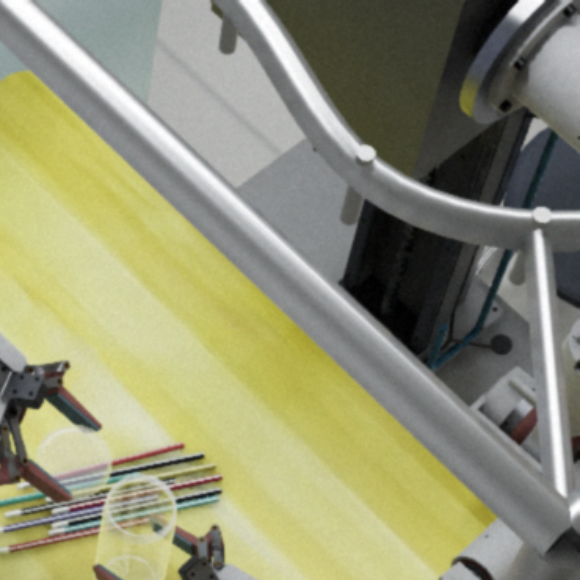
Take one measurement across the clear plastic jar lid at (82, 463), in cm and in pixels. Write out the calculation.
Actual span: about 7.2 cm
Edge pixels: (50, 432), (104, 484)
Span in the image = sqrt((104 - 50)^2 + (484 - 432)^2) = 75 px
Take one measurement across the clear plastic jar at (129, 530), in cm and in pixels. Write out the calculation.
Actual span: about 6.9 cm
Edge pixels: (100, 525), (172, 539)
Span in the image = sqrt((172 - 100)^2 + (539 - 525)^2) = 73 px
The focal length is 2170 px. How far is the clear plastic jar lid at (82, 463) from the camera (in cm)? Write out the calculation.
Distance = focal length * actual span / span in the image = 2170 * 7.2 / 75 = 208.3 cm
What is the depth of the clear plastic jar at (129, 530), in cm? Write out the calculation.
Distance = focal length * actual span / span in the image = 2170 * 6.9 / 73 = 205.1 cm
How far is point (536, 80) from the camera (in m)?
1.798
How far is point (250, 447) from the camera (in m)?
2.283
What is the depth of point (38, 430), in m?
2.283
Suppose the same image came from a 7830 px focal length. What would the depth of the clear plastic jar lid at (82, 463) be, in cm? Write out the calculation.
Distance = focal length * actual span / span in the image = 7830 * 7.2 / 75 = 751.7 cm
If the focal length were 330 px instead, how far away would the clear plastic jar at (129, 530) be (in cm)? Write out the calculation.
Distance = focal length * actual span / span in the image = 330 * 6.9 / 73 = 31.2 cm
